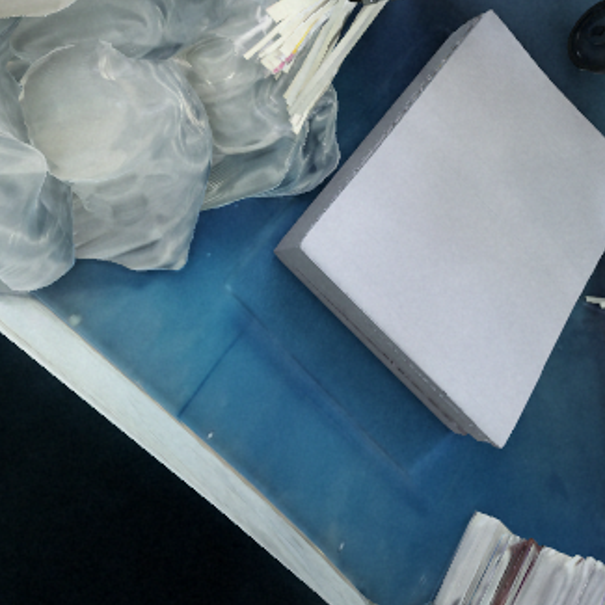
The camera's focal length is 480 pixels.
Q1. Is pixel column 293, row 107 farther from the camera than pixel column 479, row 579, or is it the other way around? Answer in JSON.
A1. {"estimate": "pixel column 479, row 579"}

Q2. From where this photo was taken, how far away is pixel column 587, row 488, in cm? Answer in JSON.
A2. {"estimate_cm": 101.4}

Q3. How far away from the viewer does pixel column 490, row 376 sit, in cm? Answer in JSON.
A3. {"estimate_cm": 78.3}

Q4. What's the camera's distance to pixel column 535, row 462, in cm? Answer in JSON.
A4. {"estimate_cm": 95.2}

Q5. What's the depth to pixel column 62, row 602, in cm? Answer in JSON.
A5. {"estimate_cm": 54.9}

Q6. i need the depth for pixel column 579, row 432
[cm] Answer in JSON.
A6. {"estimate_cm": 101.2}

